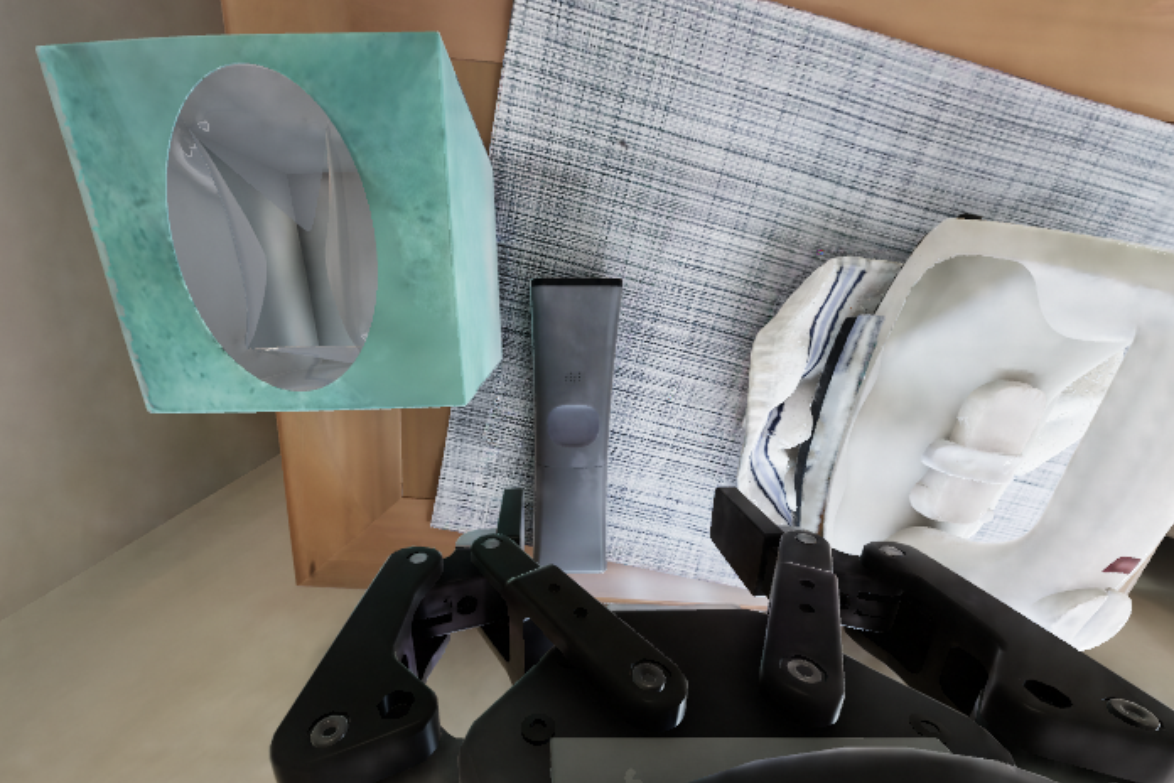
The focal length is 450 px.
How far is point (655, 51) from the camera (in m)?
0.23
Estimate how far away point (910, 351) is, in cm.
22.6
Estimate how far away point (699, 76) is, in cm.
23.3
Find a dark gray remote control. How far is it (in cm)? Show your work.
Pixel: (565, 377)
Edge pixels: (576, 277), (576, 467)
Apparent span = 467 − 277 = 190 px
True span ≈ 11.0 cm
Distance from the camera = focal length × true span / apparent span = 450 × 11.0 / 190 = 26.1 cm
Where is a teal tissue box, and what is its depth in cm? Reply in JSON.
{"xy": [321, 152], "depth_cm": 13.9}
